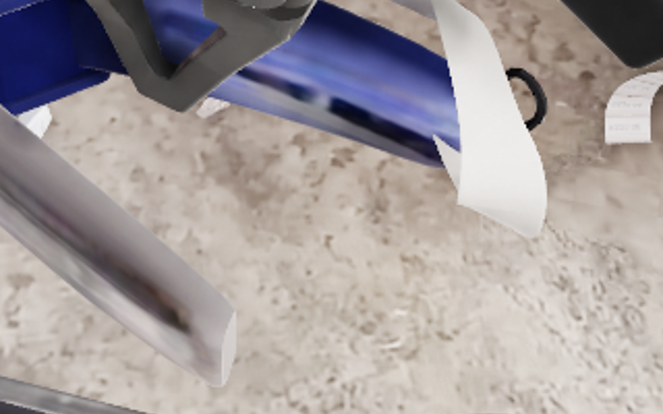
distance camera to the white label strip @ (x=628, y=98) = 0.666 meters
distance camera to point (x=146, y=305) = 0.291 meters
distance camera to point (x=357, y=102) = 0.330 meters
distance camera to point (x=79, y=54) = 0.353 meters
